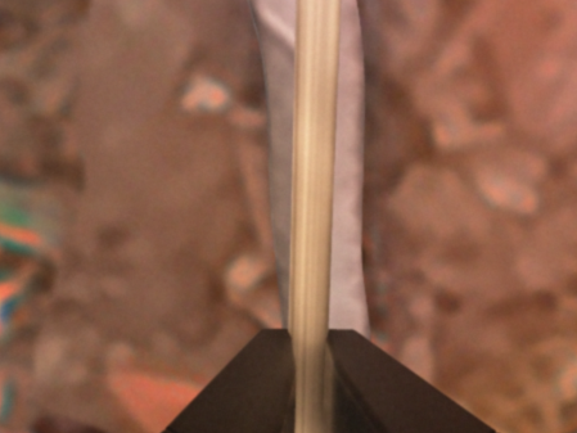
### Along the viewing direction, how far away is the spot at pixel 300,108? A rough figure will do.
About 0.09 m

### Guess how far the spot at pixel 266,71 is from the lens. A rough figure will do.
About 0.15 m

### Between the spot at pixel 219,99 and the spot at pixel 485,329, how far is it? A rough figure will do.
About 0.08 m

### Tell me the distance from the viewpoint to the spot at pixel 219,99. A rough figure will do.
About 0.16 m

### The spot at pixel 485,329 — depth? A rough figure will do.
About 0.18 m

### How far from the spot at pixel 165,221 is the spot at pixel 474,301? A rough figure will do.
About 0.07 m

